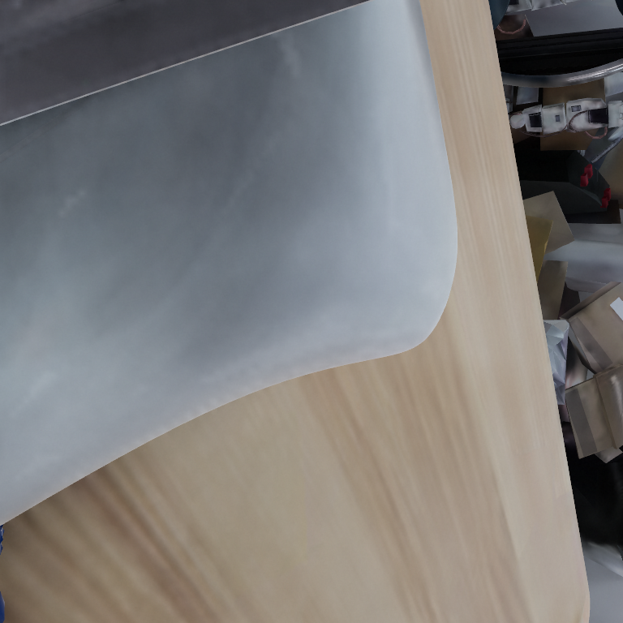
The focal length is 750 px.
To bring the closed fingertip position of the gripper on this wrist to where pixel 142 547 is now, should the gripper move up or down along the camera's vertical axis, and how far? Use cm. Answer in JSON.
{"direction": "down", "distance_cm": 2.3}

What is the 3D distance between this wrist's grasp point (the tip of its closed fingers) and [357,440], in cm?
11.1

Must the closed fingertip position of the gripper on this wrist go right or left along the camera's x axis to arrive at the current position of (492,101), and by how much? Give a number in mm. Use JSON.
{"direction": "right", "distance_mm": 62}

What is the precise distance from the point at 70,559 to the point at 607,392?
167.3 centimetres

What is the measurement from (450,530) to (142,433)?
0.729 ft

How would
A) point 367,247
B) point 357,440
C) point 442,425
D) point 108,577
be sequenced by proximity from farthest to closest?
point 442,425
point 357,440
point 108,577
point 367,247

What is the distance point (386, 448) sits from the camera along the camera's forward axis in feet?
0.79

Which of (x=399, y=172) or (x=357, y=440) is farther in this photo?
(x=357, y=440)

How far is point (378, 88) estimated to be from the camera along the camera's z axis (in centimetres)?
10.8

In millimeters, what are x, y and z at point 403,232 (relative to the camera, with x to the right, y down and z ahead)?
(16, -14, 130)

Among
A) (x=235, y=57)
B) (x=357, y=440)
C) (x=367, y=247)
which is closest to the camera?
(x=235, y=57)

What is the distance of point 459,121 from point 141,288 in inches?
7.91

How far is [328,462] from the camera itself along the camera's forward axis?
0.21 meters

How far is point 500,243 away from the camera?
0.30 metres

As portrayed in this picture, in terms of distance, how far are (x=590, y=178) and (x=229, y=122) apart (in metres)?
1.82

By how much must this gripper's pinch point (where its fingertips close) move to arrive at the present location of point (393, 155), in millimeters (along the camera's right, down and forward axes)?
(9, -52, 4)

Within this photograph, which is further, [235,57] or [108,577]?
[108,577]

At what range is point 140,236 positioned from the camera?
72 millimetres

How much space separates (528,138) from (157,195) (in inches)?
72.84

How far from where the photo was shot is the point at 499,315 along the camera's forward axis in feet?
1.00

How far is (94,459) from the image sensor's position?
3.42 inches

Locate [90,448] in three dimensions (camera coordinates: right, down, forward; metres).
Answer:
(-0.025, 0.015, 0.084)

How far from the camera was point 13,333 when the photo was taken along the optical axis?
0.06 m

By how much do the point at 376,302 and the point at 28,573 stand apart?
0.262 feet

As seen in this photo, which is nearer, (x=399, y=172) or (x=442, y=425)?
(x=399, y=172)

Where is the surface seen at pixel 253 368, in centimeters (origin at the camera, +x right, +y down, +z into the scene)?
(-0.8, 0.8, 10.8)

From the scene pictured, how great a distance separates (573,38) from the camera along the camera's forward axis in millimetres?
1447
